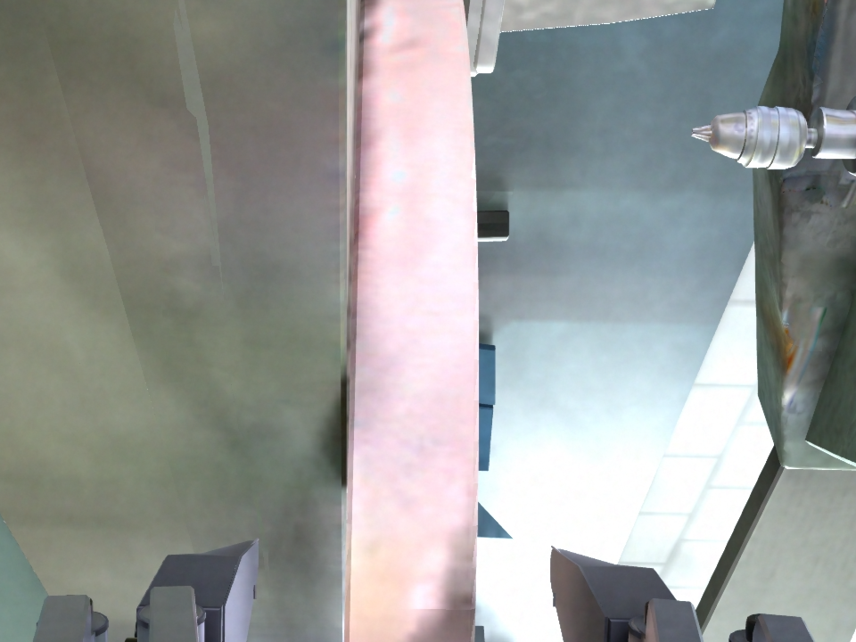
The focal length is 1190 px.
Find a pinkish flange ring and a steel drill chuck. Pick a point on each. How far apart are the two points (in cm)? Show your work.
Pinkish flange ring: pixel (403, 142), depth ≈ 21.7 cm
Steel drill chuck: pixel (728, 135), depth ≈ 113.6 cm
Difference in the image plane ≈ 38.4 cm
Depth difference = 113.6 − 21.7 = 91.9 cm
Straight-line distance = √(difference in the image plane² + depth difference²) = √(38.4² + 91.9²) = 99.6 cm
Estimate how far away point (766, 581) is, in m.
1.737
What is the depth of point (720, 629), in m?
1.805
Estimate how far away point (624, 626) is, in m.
0.169
